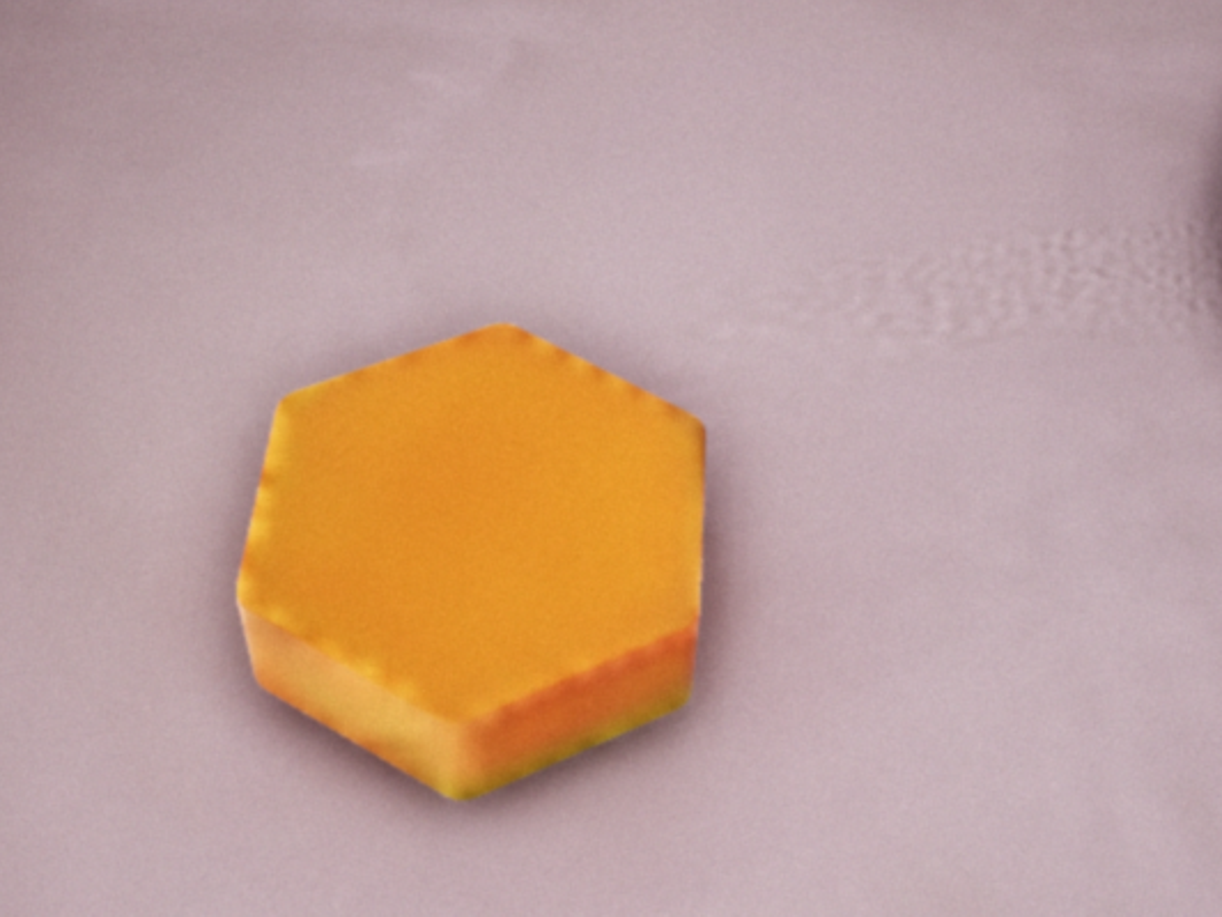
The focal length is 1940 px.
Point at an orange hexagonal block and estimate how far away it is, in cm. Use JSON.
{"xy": [467, 538], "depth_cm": 19.8}
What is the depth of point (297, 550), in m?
0.195
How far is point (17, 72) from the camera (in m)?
0.262
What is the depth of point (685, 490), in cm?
20.4
